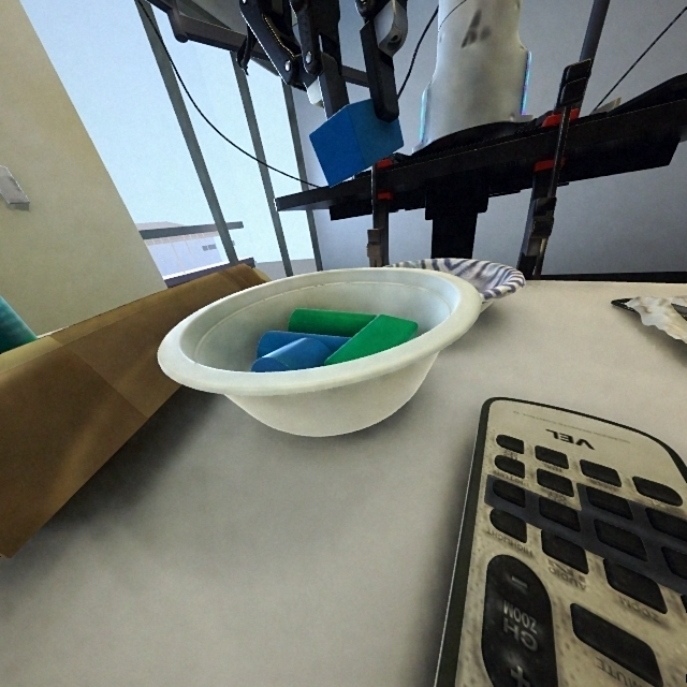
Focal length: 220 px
The range from the camera to the blue block at (364, 136) is 12.7 cm.
The depth at the cream napkin at (659, 312) is 15.1 cm.
For pixel (444, 58) versus the white bowl at (442, 298), the deeper object is pixel (444, 58).
